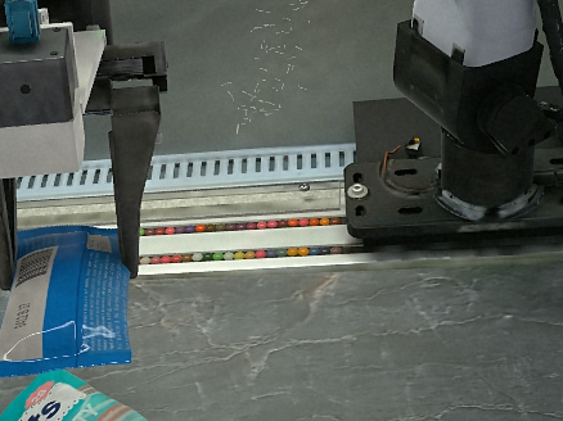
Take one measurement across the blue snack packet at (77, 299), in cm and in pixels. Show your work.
True span: about 5.0 cm
Endpoints: (7, 302), (126, 298)
Span in pixels = sqrt((126 - 7)^2 + (302 - 298)^2) = 119 px
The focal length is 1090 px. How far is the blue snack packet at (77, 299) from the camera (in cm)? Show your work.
Depth = focal length * true span / span in pixels = 1090 * 5.0 / 119 = 45.8 cm
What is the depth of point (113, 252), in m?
0.488
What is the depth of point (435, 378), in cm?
68.6
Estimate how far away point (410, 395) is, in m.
0.679
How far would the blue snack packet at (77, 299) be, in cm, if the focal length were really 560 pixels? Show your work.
Depth = focal length * true span / span in pixels = 560 * 5.0 / 119 = 23.5 cm
